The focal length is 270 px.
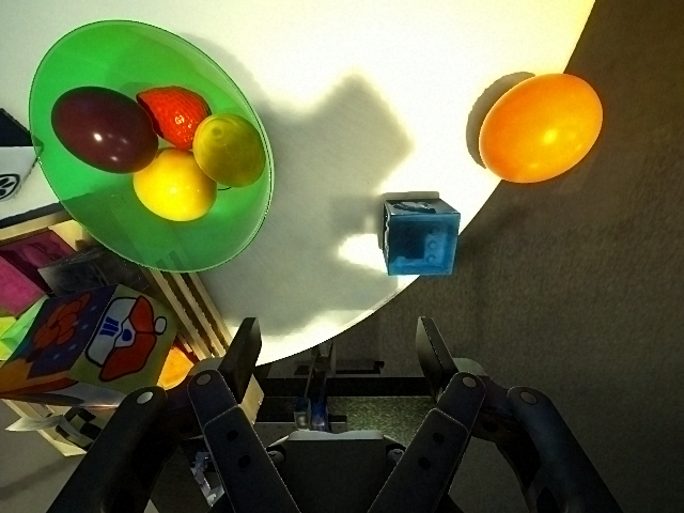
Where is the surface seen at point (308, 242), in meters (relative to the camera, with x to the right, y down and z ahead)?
(-0.035, -0.015, 0.283)

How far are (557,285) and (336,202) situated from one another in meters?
1.703

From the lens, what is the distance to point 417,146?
0.788 ft

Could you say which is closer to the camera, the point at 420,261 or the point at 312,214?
the point at 420,261

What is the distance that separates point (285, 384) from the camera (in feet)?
1.528

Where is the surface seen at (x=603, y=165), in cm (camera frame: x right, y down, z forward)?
(116.9, -40.9, 121.3)

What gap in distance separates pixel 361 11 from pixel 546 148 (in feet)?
0.543

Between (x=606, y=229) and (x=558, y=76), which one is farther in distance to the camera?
(x=606, y=229)

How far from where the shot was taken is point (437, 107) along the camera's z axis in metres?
0.227

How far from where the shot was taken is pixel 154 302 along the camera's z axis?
0.248 meters

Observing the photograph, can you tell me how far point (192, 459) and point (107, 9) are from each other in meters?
0.647

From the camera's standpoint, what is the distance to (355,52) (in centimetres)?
21.4

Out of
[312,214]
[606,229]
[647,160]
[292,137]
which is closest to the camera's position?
[292,137]

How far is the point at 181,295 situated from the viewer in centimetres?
27.9

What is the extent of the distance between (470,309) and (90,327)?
1.671 m

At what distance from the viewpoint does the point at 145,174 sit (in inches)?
7.94

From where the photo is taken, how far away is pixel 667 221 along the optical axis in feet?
4.279
